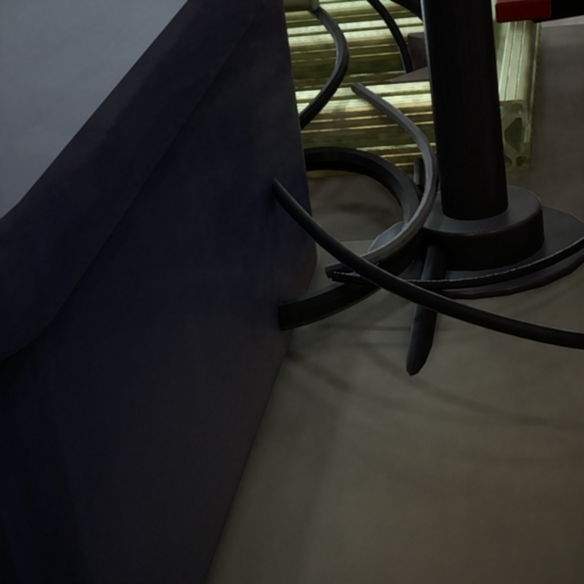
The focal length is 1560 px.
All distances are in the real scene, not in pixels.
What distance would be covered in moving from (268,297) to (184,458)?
142mm

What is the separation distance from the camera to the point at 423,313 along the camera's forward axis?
649mm

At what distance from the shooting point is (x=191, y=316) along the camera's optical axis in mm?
503

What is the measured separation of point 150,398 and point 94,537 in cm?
6.4

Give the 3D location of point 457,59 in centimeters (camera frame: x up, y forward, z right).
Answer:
(9.9, 66.4, 7.0)

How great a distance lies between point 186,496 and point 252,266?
0.427 feet

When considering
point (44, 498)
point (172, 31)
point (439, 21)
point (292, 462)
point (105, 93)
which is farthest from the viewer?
point (439, 21)

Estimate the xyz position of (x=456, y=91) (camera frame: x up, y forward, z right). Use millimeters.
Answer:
(86, 670, 71)

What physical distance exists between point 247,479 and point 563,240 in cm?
22.0

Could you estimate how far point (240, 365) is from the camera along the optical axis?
566mm

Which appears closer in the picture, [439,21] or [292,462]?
[292,462]

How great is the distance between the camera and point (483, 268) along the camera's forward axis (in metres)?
0.688

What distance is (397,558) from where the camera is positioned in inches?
19.86

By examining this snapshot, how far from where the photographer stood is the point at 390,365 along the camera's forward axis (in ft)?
2.057

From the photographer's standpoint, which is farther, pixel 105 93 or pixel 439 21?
pixel 439 21

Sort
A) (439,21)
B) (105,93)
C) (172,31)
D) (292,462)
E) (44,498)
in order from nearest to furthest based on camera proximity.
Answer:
1. (44,498)
2. (105,93)
3. (172,31)
4. (292,462)
5. (439,21)

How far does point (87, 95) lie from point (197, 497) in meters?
0.147

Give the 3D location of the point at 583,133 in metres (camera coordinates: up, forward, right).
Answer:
(0.085, 0.841, 0.157)

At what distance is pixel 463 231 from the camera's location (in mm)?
684

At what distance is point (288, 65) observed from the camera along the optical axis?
2.235 feet

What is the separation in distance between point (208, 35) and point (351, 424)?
16.4 cm

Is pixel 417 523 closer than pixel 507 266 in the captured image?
Yes

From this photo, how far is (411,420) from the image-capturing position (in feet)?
1.917
